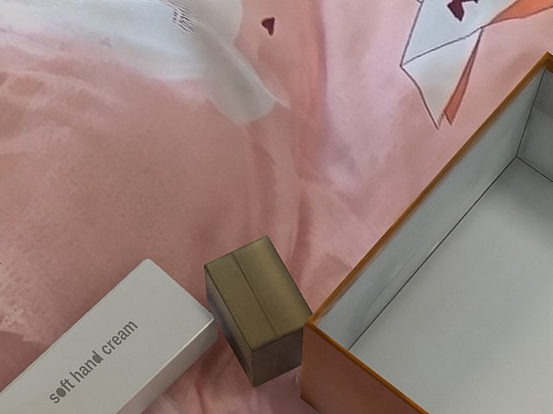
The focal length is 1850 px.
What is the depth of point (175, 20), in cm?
105.0
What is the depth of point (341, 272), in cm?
106.3
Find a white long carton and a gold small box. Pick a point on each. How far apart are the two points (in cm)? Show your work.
White long carton: pixel (139, 314), depth: about 101.6 cm
Gold small box: pixel (262, 297), depth: about 99.6 cm
Offset in the image plane: about 6.8 cm
Depth offset = 101.6 - 99.6 = 2.0 cm
Distance = sqrt(offset in the image plane^2 + depth offset^2) = sqrt(6.8^2 + 2.0^2) = 7.1 cm
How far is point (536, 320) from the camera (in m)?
1.044
